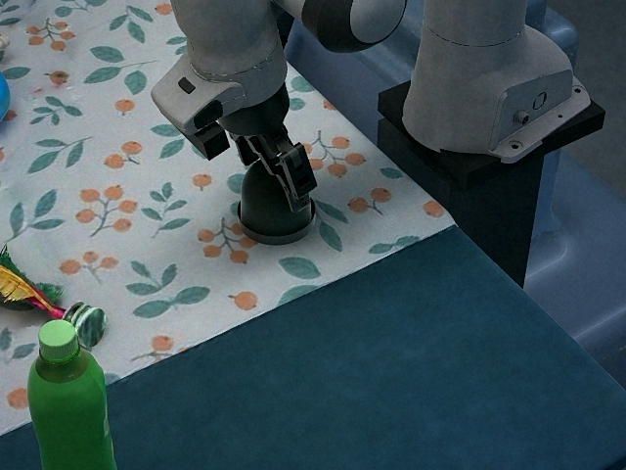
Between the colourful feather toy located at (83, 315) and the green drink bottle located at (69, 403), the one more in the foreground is the green drink bottle.
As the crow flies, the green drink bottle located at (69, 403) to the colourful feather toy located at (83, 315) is 25 cm.
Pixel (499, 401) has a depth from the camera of 131 cm.
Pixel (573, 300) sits 201 cm from the camera.
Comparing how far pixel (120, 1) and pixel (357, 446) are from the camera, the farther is pixel (120, 1).
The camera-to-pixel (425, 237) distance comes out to 146 cm.
